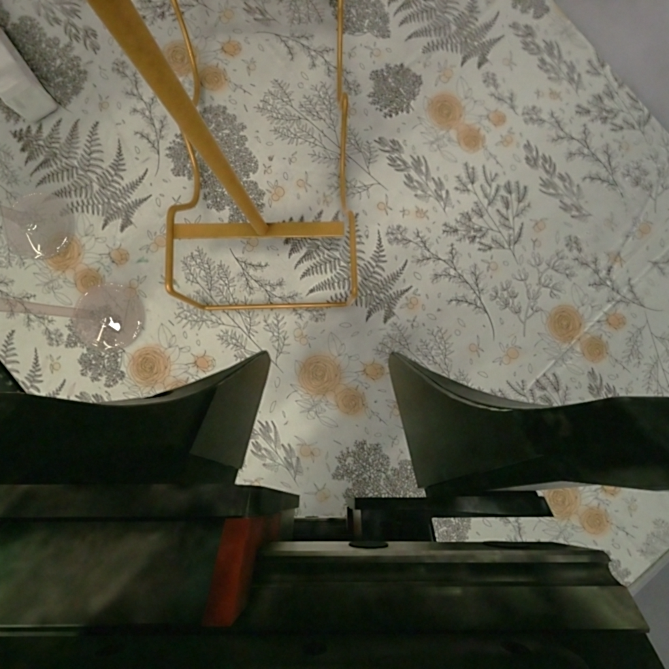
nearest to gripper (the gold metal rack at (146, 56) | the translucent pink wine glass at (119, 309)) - The gold metal rack
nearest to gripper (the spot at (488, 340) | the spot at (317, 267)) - The spot at (317, 267)
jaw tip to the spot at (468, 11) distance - 40.9 centimetres
